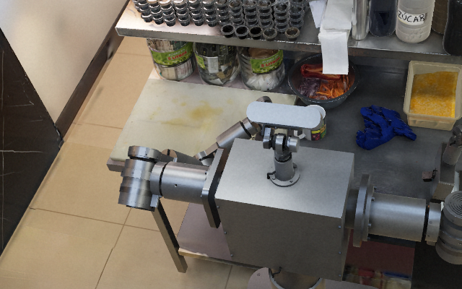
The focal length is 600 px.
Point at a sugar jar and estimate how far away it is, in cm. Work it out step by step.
Location: (414, 31)
Edge pixels: (397, 19), (431, 22)
Apparent span = sqrt((431 - 397)**2 + (22 - 19)**2) = 34 px
True span ~ 9.8 cm
Distance = focal length * true span / apparent span = 600 * 9.8 / 34 = 172.9 cm
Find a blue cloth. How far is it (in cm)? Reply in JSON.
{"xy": [376, 124], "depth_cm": 204.2}
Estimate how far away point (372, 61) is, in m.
2.235
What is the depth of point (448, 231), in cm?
127.0
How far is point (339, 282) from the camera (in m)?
2.271
